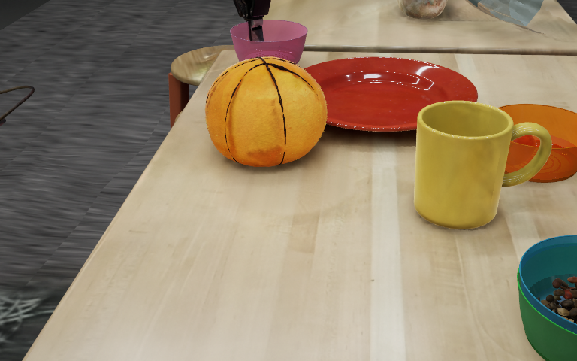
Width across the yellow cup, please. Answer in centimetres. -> 11.8 cm
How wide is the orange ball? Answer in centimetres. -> 13.6 cm
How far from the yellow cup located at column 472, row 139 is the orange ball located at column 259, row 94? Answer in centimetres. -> 23.8 cm
